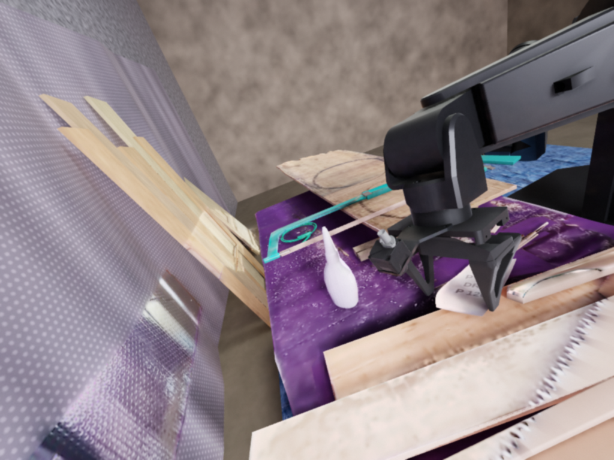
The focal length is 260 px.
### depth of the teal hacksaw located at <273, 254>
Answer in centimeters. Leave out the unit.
40.1

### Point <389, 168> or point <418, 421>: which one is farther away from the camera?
point <389, 168>

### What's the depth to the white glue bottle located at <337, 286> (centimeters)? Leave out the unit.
35.2

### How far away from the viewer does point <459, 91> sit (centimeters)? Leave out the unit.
25.7

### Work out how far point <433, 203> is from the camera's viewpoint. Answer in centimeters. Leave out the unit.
24.8

